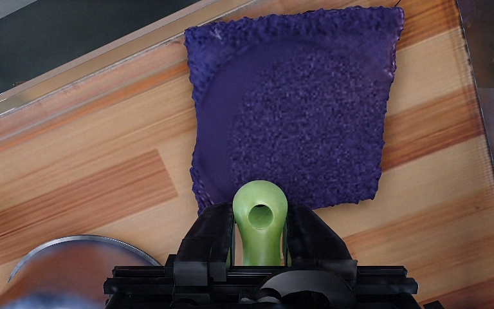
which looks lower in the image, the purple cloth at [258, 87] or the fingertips The fingertips.
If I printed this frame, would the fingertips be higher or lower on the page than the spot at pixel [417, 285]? Higher.
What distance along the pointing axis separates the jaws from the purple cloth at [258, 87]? About 0.8 in.
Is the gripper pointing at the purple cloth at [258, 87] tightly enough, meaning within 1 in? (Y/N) N
